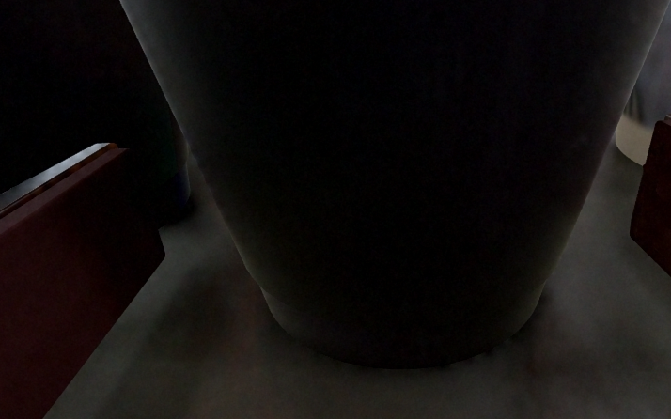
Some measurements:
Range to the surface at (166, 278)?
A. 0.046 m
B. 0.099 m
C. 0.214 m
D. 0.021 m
B
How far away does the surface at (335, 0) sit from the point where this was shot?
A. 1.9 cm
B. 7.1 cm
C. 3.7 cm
C
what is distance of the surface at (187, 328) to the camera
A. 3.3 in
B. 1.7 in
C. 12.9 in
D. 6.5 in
A
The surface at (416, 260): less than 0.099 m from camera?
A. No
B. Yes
B
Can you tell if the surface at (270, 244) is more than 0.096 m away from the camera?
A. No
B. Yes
A
